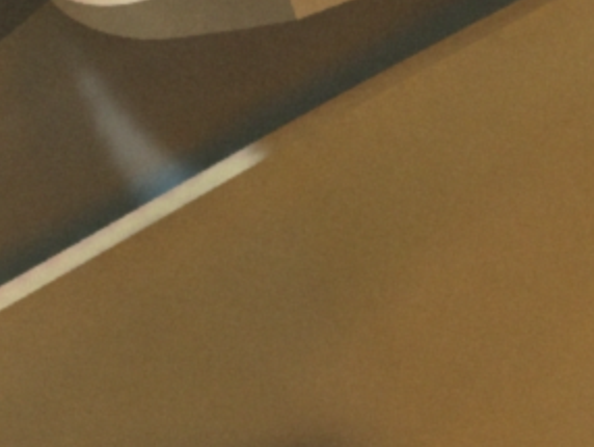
(1) Compute the depth of the surface at <424, 138> in camera coordinates.
Solution: 2.5 in.
(2) Would you say the surface at <183, 92> or the surface at <175, 308> is farther from the camera?
Solution: The surface at <183, 92>.
(3) Estimate how far from the lens the surface at <468, 319> is.
Solution: 2.9 in.
